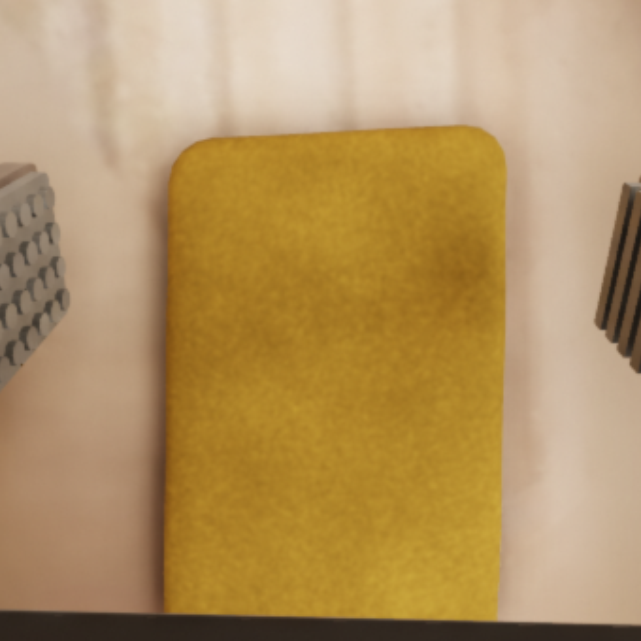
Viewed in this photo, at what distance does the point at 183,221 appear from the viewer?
12.8 centimetres

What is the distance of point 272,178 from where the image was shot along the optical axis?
127mm

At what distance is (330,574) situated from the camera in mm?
133

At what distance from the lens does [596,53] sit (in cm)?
13.6

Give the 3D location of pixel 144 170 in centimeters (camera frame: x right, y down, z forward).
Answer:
(-3.9, -3.4, 14.2)

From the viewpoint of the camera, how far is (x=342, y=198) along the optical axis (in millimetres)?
126

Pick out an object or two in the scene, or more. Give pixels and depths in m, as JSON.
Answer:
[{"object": "yellow sponge", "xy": [321, 440], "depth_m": 0.131}]

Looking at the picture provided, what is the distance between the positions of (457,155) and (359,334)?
1.57 inches

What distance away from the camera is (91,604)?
15.2 cm

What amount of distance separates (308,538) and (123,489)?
46 mm

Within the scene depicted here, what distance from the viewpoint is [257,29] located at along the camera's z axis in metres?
0.138

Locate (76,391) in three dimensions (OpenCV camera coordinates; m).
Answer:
(-0.055, 0.015, 0.147)

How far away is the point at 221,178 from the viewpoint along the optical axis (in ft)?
0.416
